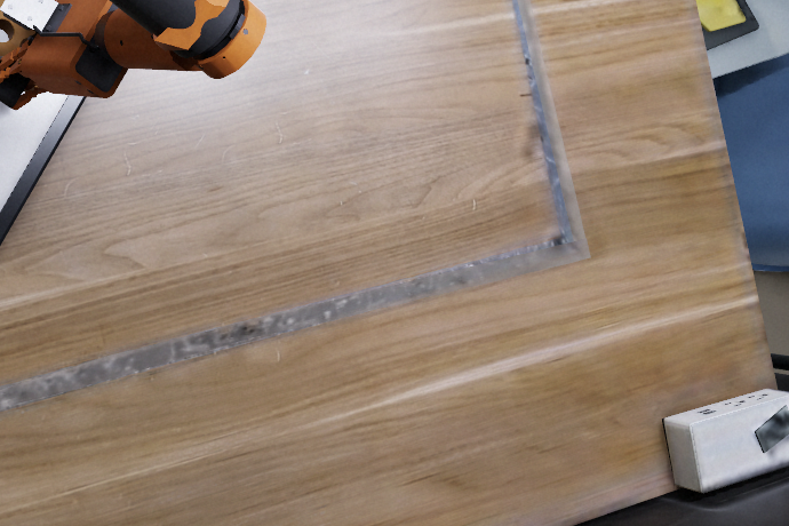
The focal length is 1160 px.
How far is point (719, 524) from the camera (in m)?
1.091
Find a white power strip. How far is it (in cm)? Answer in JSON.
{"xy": [709, 456], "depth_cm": 116.8}
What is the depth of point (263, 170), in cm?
109.3
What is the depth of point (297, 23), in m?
1.116
